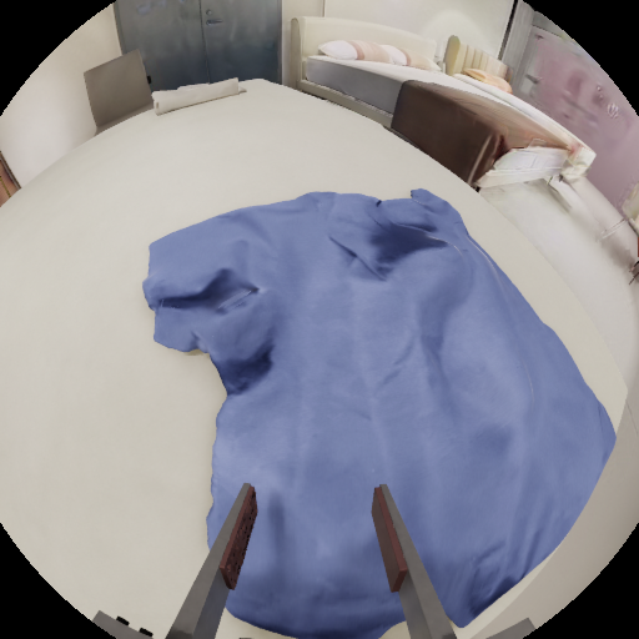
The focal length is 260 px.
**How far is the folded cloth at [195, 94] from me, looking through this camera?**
54 cm

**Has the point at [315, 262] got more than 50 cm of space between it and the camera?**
no

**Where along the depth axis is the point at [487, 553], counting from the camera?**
11 cm

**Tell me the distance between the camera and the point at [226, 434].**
16 cm

